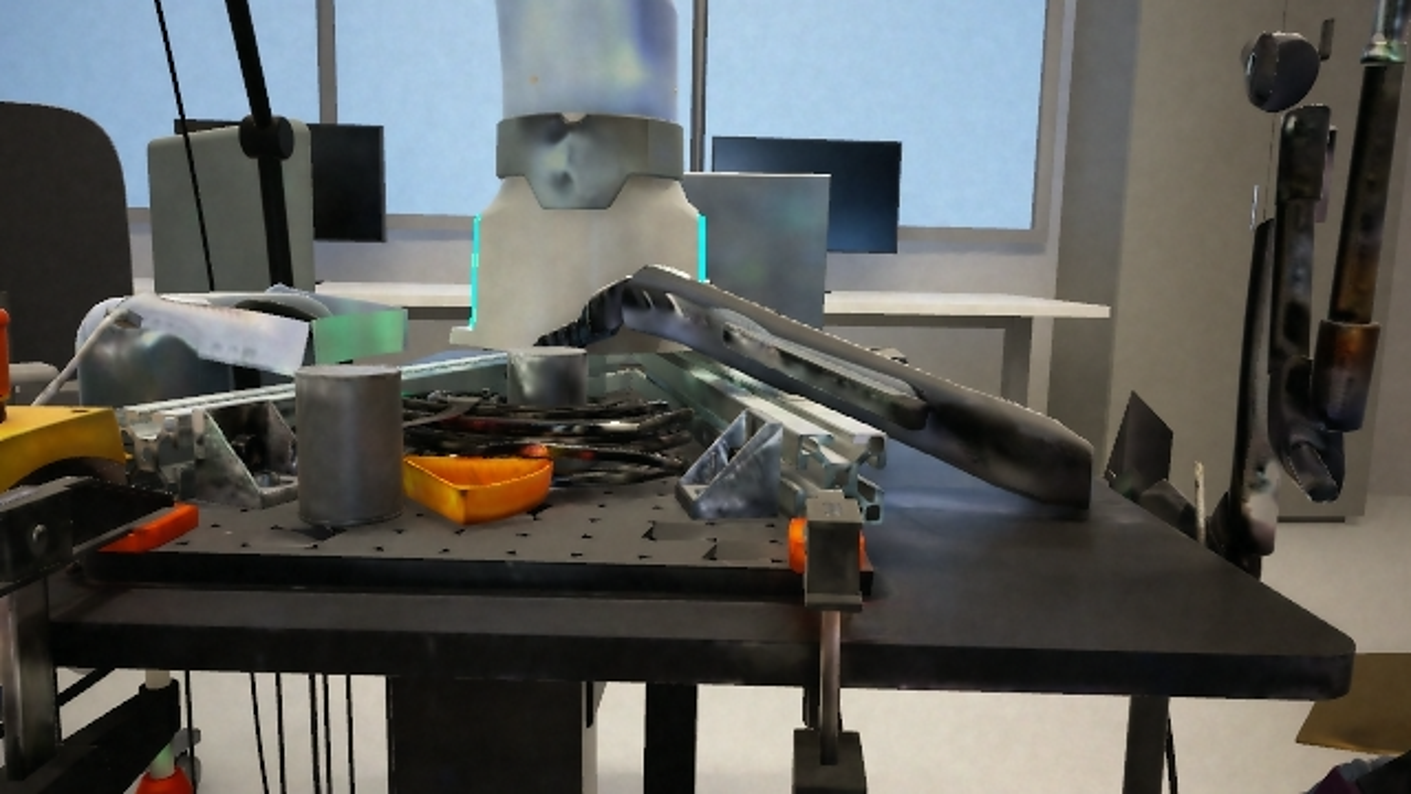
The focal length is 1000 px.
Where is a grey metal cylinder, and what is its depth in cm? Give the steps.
Position in the image: (340, 411)
Edges: (347, 364), (352, 526)
Apparent size = sqrt((352 - 347)^2 + (526 - 364)^2) = 162 px
Actual size: about 7.0 cm
Distance from the camera = focal length * actual size / apparent size = 1000 * 7.0 / 162 = 43.2 cm
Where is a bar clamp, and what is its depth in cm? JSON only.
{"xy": [830, 583], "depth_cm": 30.1}
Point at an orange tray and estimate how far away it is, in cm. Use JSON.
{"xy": [479, 490], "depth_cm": 41.3}
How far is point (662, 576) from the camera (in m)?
0.373
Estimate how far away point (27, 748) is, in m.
0.325
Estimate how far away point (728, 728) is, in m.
1.810
